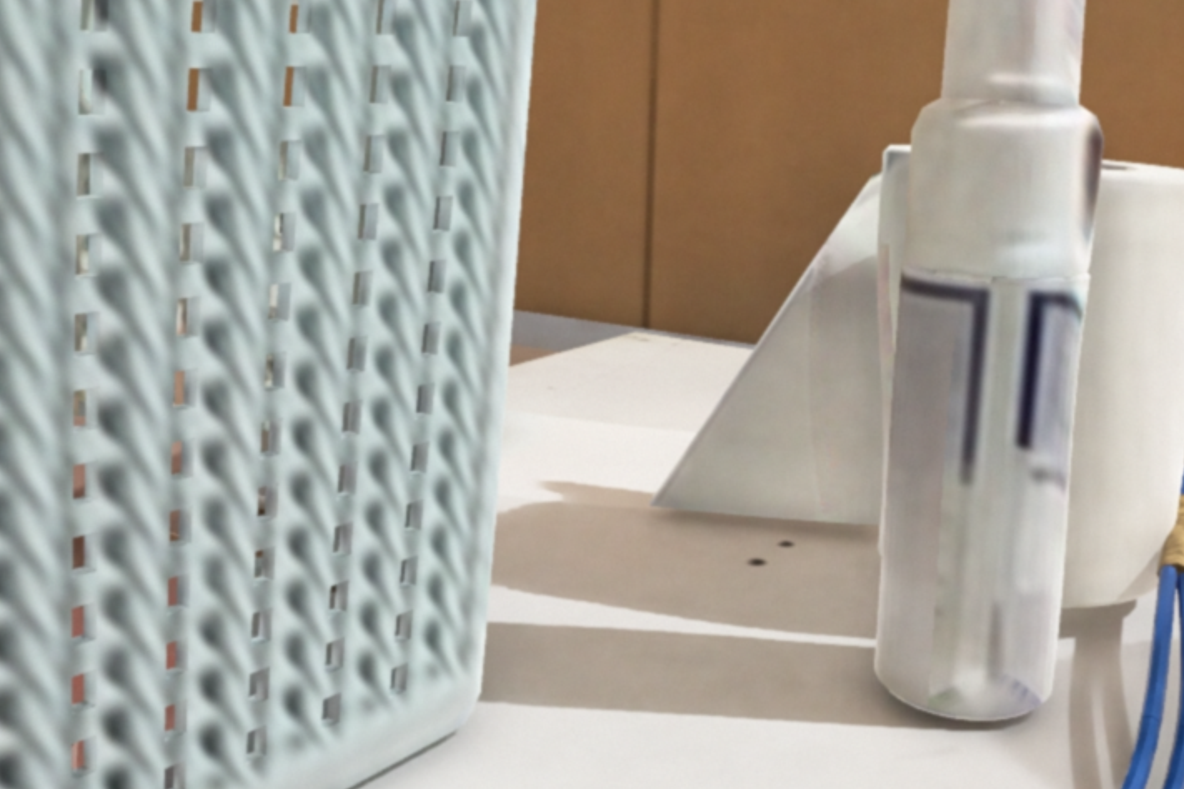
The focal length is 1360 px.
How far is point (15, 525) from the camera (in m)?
0.153
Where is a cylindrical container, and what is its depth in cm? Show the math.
Pixel: (981, 563)
Edges: (901, 277), (1087, 294)
Apparent size = sqrt((1087 - 901)^2 + (294 - 277)^2) = 187 px
Real size: about 3.2 cm
Distance = focal length * real size / apparent size = 1360 * 3.2 / 187 = 23.3 cm
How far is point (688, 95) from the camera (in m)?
1.088
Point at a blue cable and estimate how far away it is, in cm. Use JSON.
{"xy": [1181, 560], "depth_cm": 28.1}
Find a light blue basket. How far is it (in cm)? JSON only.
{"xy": [109, 308], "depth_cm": 15.8}
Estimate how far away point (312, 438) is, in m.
0.188
